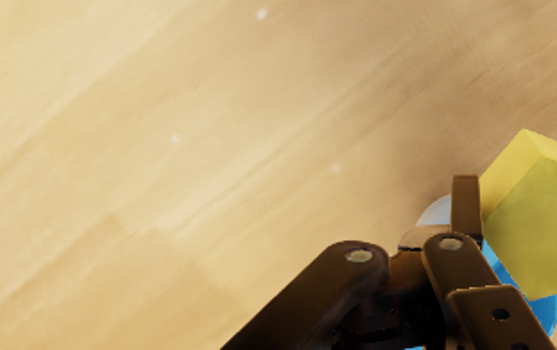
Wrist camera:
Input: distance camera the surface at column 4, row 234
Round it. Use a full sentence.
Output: The surface at column 4, row 234 lies at roughly 39 cm from the camera.
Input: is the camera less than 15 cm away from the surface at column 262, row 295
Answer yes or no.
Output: No
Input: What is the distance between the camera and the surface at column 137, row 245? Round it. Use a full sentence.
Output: Looking through the camera, the surface at column 137, row 245 is about 37 cm away.
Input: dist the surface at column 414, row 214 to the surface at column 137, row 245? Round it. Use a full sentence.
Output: The distance of the surface at column 414, row 214 from the surface at column 137, row 245 is about 16 cm.
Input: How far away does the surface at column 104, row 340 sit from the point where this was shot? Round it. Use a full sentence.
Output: From the lens, the surface at column 104, row 340 is about 40 cm away.
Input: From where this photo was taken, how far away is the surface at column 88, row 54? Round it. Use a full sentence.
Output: The estimated depth of the surface at column 88, row 54 from the camera is 35 cm.
